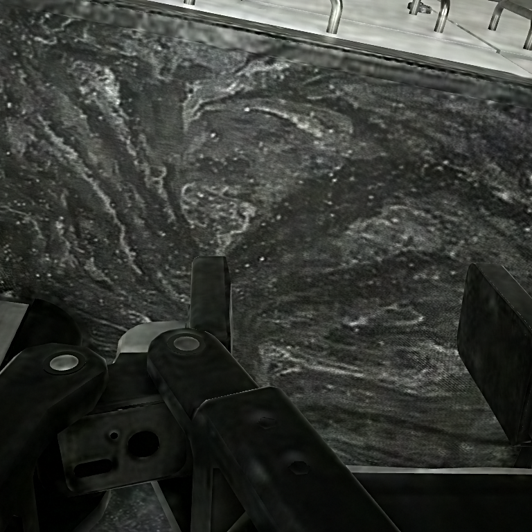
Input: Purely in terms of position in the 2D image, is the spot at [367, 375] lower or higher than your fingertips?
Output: Lower.
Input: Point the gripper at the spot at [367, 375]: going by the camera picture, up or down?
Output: down
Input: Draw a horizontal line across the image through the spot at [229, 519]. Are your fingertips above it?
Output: Yes.
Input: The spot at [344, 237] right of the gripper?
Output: Yes.
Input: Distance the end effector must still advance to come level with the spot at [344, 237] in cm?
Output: 29.2
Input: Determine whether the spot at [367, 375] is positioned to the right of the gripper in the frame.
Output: Yes.
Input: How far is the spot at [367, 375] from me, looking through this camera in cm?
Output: 52.7
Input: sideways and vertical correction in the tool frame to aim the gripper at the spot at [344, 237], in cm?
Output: 5.1 right / 10.1 down
